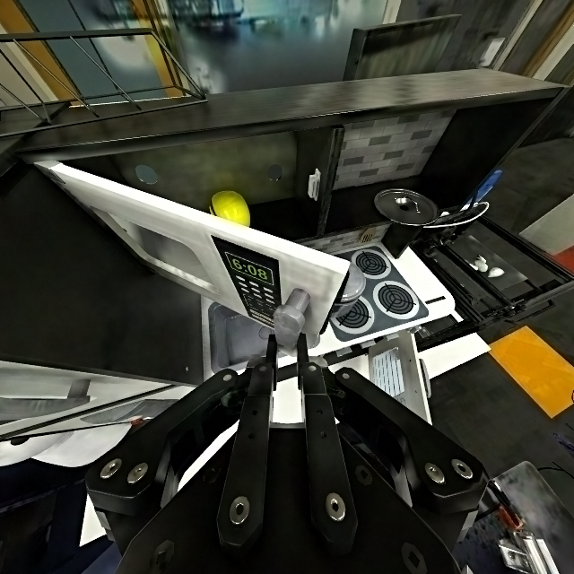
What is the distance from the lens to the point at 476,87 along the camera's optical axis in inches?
8.81

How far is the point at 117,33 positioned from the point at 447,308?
27.85 inches

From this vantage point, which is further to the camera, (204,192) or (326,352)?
(326,352)

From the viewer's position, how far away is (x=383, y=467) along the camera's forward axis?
899 mm

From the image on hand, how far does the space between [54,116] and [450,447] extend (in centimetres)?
40.3

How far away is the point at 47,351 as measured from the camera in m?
0.132

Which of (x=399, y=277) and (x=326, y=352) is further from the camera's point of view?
(x=399, y=277)

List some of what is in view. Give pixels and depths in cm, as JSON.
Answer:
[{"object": "wire basket", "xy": [3, 37], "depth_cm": 13.9}]

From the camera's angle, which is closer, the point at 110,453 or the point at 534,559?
the point at 110,453

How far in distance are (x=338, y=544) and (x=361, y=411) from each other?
6.0cm

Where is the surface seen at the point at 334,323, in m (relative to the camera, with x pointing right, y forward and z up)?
(0.120, 0.449, -0.091)

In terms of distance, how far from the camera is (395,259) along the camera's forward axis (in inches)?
21.96

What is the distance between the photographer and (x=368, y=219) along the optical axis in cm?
34.0

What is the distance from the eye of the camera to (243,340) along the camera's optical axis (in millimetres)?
498

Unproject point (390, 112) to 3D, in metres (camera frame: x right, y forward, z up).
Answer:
(0.112, 0.194, 0.189)

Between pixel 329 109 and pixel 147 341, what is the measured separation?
0.350 metres

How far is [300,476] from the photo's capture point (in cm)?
5.8

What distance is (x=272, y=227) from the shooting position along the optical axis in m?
0.331
